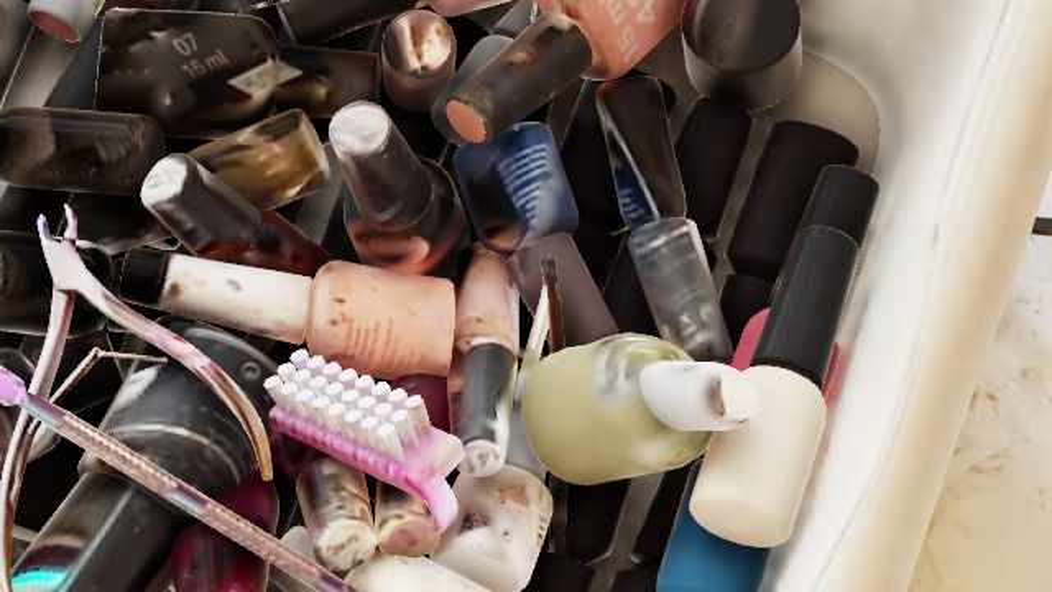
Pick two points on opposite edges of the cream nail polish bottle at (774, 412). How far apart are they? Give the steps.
Physical size ≈ 7.8 cm
Endpoints: (732, 540), (836, 230)
Apparent size = sqrt((836 - 732)^2 + (540 - 230)^2) = 327 px
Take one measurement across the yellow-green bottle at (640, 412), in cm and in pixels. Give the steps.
Physical size ≈ 3.2 cm
Endpoints: (625, 334), (653, 473)
Apparent size = sqrt((653 - 625)^2 + (473 - 334)^2) = 142 px
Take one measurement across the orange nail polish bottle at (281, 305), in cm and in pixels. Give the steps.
Physical size ≈ 8.0 cm
Endpoints: (120, 278), (453, 335)
Apparent size = sqrt((453 - 120)^2 + (335 - 278)^2) = 338 px
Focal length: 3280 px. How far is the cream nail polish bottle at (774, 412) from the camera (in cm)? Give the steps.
Depth = focal length * physical size / apparent size = 3280 * 7.8 / 327 = 78.2 cm
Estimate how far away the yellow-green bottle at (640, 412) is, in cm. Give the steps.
Depth = focal length * physical size / apparent size = 3280 * 3.2 / 142 = 73.9 cm
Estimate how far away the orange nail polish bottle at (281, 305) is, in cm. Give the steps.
Depth = focal length * physical size / apparent size = 3280 * 8.0 / 338 = 77.6 cm
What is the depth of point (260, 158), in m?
0.797
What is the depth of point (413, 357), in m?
0.772
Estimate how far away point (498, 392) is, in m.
0.764
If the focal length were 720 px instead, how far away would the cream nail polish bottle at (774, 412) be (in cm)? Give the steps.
Depth = focal length * physical size / apparent size = 720 * 7.8 / 327 = 17.2 cm
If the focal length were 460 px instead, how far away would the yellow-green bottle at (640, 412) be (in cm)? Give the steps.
Depth = focal length * physical size / apparent size = 460 * 3.2 / 142 = 10.4 cm
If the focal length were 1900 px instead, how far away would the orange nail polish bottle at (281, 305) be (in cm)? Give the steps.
Depth = focal length * physical size / apparent size = 1900 * 8.0 / 338 = 45.0 cm
